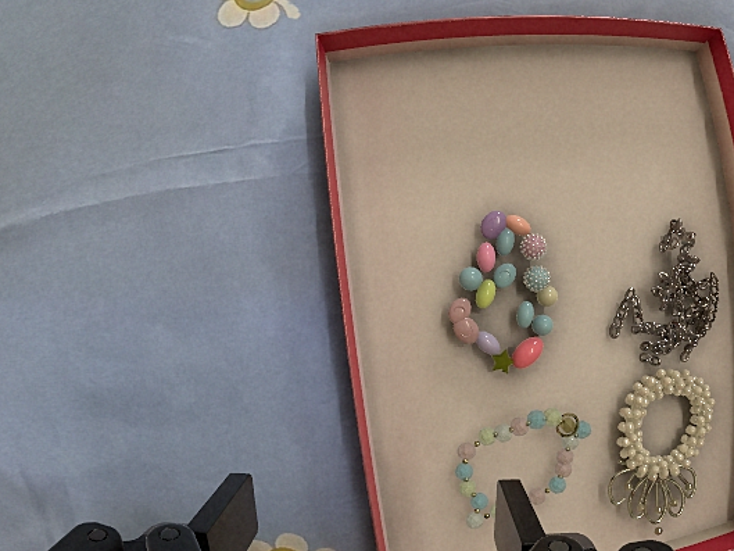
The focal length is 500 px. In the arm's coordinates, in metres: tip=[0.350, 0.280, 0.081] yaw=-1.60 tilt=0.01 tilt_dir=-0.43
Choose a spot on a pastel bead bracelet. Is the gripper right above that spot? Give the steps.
Pastel bead bracelet: pixel (519, 429)
Spot straight below the gripper: (387, 417)
Error right in the picture ≈ 0.059 m
Error up in the picture ≈ 0.002 m
Picture right, in the arm's axes = (cos(yaw), sin(yaw)) = (cos(-1.60), sin(-1.60)) = (-0.029, -1.000)
Picture up, in the arm's axes = (-sin(yaw), cos(yaw)) = (1.000, -0.029)
Move = error right × picture right + error up × picture up = 0.059 × (-0.029, -1.000) + 0.002 × (1.000, -0.029) = (0.000, -0.059) m
Goal = tip + move = (0.350, 0.280) + (0.000, -0.059) = (0.350, 0.221) m
Length of the move = √(0.000² + (-0.059)²) = 0.059 m
Lined up (within 0.02 m)? 0.059 ≥ 0.02, so no
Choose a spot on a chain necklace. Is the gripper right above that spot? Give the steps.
Chain necklace: pixel (679, 326)
Spot straight below the gripper: (387, 417)
Error right in the picture ≈ 0.145 m
Error up in the picture ≈ 0.044 m
Picture right, in the arm's axes = (cos(yaw), sin(yaw)) = (cos(-1.60), sin(-1.60)) = (-0.029, -1.000)
Picture up, in the arm's axes = (-sin(yaw), cos(yaw)) = (1.000, -0.029)
Move = error right × picture right + error up × picture up = 0.145 × (-0.029, -1.000) + 0.044 × (1.000, -0.029) = (0.040, -0.146) m
Goal = tip + move = (0.350, 0.280) + (0.040, -0.146) = (0.390, 0.134) m
Length of the move = √(0.040² + (-0.146)²) = 0.151 m
Lined up (within 0.02 m)? 0.151 ≥ 0.02, so no
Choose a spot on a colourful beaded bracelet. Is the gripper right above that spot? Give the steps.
Colourful beaded bracelet: pixel (534, 344)
Spot straight below the gripper: (387, 417)
Error right in the picture ≈ 0.067 m
Error up in the picture ≈ 0.037 m
Picture right, in the arm's axes = (cos(yaw), sin(yaw)) = (cos(-1.60), sin(-1.60)) = (-0.029, -1.000)
Picture up, in the arm's axes = (-sin(yaw), cos(yaw)) = (1.000, -0.029)
Move = error right × picture right + error up × picture up = 0.067 × (-0.029, -1.000) + 0.037 × (1.000, -0.029) = (0.035, -0.068) m
Goal = tip + move = (0.350, 0.280) + (0.035, -0.068) = (0.385, 0.212) m
Length of the move = √(0.035² + (-0.068)²) = 0.076 m
Lined up (within 0.02 m)? 0.076 ≥ 0.02, so no
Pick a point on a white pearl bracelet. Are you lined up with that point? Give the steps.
White pearl bracelet: pixel (632, 443)
Spot straight below the gripper: (387, 417)
Error right in the picture ≈ 0.120 m
Error up in the picture ≈ -0.012 m
Picture right, in the arm's axes = (cos(yaw), sin(yaw)) = (cos(-1.60), sin(-1.60)) = (-0.029, -1.000)
Picture up, in the arm's axes = (-sin(yaw), cos(yaw)) = (1.000, -0.029)
Move = error right × picture right + error up × picture up = 0.120 × (-0.029, -1.000) + (-0.012) × (1.000, -0.029) = (-0.015, -0.120) m
Goal = tip + move = (0.350, 0.280) + (-0.015, -0.120) = (0.335, 0.160) m
Length of the move = √((-0.015)² + (-0.120)²) = 0.121 m
Lined up (within 0.02 m)? 0.121 ≥ 0.02, so no
